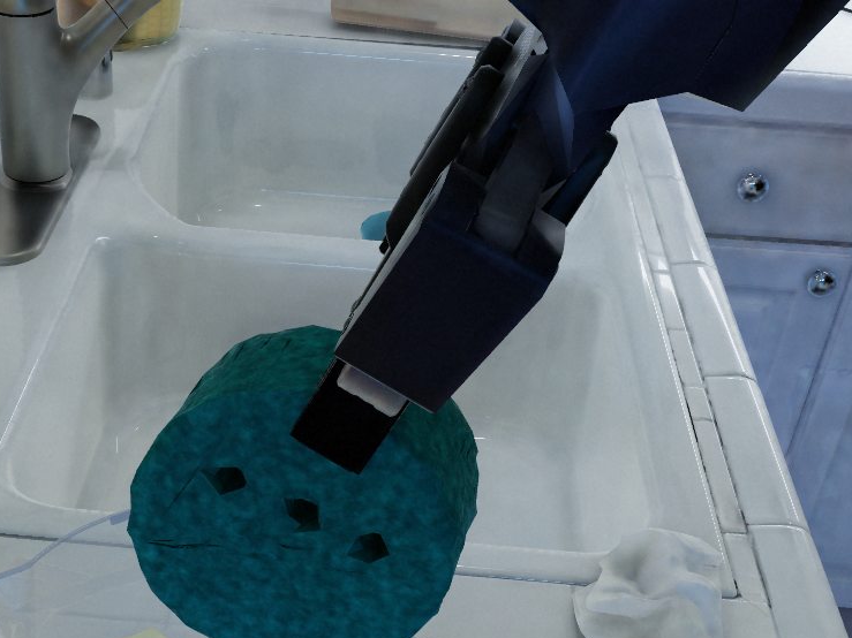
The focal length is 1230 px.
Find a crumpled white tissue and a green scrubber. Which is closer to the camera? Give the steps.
Crumpled white tissue: at (679, 606), depth ≈ 65.2 cm
Green scrubber: at (289, 518), depth ≈ 33.5 cm
Depths: 33.5 < 65.2
Answer: green scrubber
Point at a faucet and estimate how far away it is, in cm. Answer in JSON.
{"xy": [34, 61], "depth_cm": 96.2}
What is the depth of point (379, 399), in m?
0.291
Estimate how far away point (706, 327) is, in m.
0.931
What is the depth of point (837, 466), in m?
1.684
